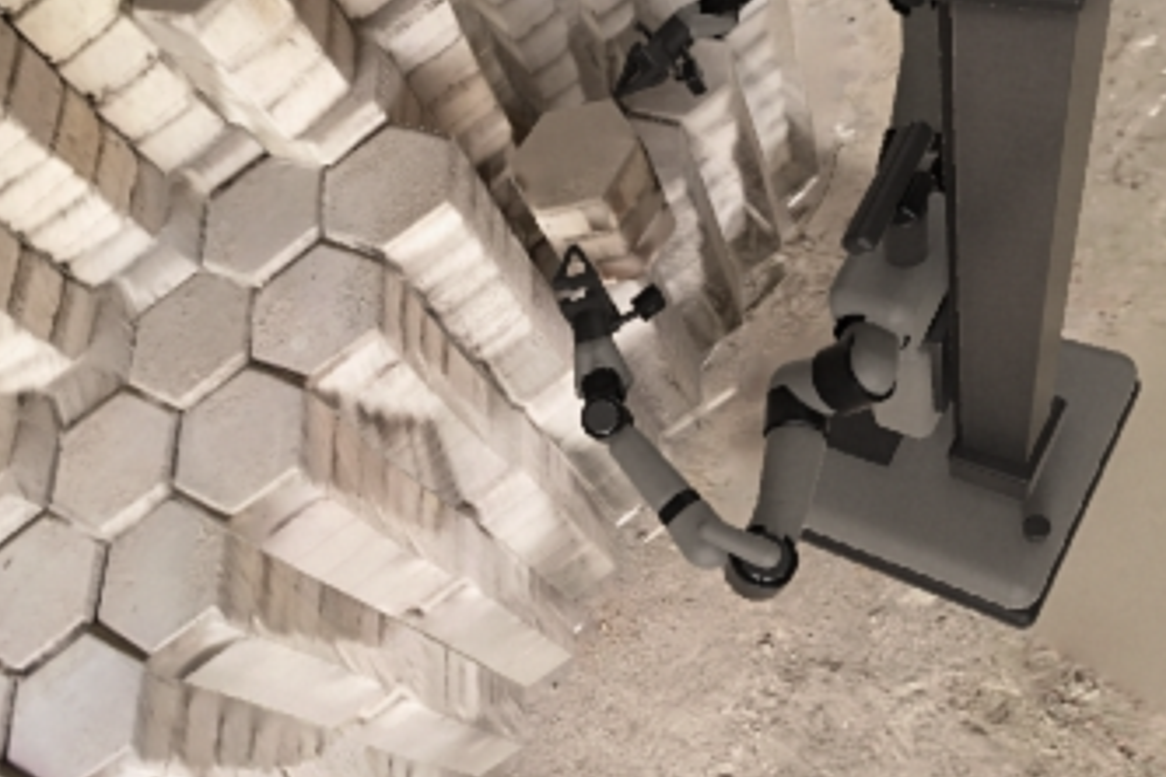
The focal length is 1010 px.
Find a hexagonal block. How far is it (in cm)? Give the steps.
Location: (593, 180)
Edge pixels: (525, 204), (637, 135)
Span in the image = √((637 − 525)² + (204 − 135)²) = 132 px
Actual span ≈ 19.7 cm
Distance = focal length × actual span ÷ span in the image = 1010 × 19.7 ÷ 132 = 150.7 cm
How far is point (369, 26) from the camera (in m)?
1.42
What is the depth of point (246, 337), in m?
1.35
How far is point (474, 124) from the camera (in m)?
1.61
